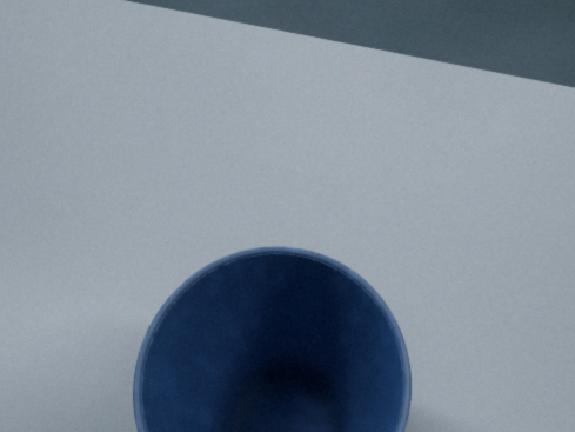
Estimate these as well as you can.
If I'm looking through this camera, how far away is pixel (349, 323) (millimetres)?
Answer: about 176 mm
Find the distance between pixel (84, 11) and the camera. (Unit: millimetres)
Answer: about 389 mm
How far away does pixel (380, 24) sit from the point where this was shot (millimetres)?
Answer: about 1497 mm
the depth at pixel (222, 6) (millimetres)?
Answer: about 1554 mm
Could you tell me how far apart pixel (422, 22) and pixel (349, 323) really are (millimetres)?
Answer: about 1510 mm
